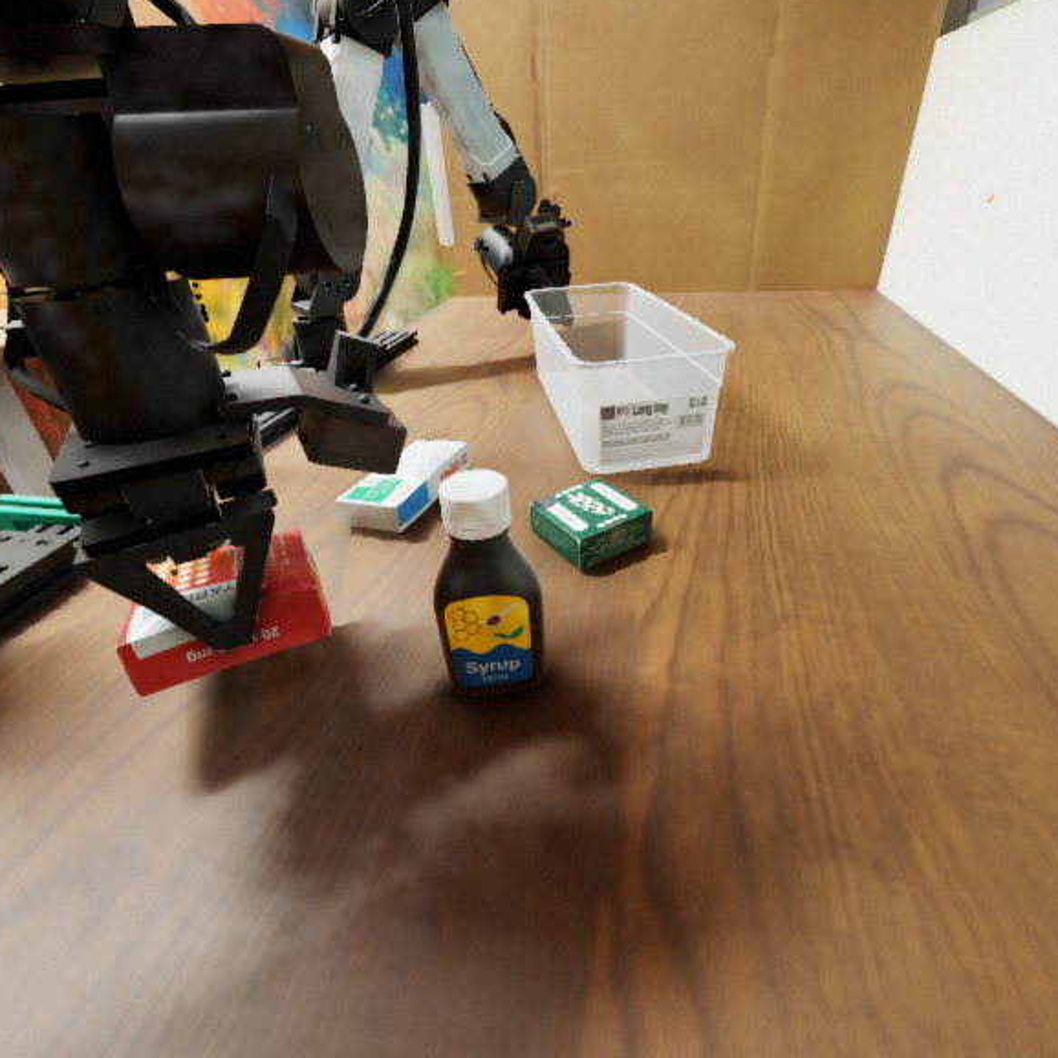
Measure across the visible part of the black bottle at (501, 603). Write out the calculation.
True size ≈ 5.0 cm
Opposite edges: (434, 611), (541, 599)
Size in the image = sqrt((541 - 434)^2 + (611 - 599)^2) = 108 px
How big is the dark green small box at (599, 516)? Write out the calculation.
True size ≈ 7.0 cm
Opposite edges: (545, 541), (636, 500)
Size in the image = sqrt((636 - 545)^2 + (541 - 500)^2) = 100 px
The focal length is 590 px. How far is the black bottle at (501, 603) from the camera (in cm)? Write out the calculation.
Depth = focal length * true size / size in the image = 590 * 5.0 / 108 = 27.3 cm
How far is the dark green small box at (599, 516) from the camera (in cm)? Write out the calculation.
Depth = focal length * true size / size in the image = 590 * 7.0 / 100 = 41.3 cm
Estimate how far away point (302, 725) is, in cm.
29.0
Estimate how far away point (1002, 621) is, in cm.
32.3
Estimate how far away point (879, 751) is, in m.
0.259
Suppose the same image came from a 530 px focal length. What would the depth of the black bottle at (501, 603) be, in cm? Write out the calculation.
Depth = focal length * true size / size in the image = 530 * 5.0 / 108 = 24.5 cm
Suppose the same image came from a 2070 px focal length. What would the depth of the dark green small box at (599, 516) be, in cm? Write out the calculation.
Depth = focal length * true size / size in the image = 2070 * 7.0 / 100 = 144.9 cm
